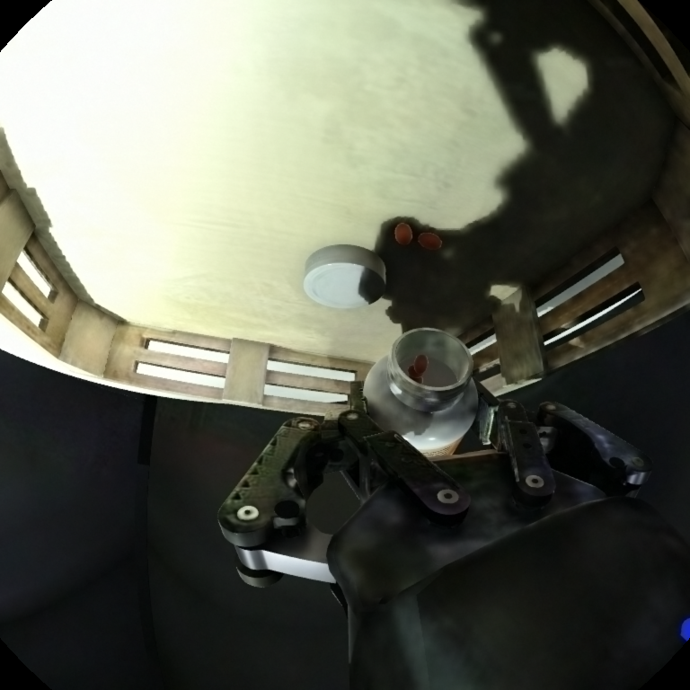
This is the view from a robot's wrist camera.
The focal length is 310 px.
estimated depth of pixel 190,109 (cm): 6.9
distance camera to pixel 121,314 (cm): 19.6
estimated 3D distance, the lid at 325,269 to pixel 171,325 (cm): 15.0
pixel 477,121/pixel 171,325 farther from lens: pixel 171,325
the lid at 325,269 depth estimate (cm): 13.3
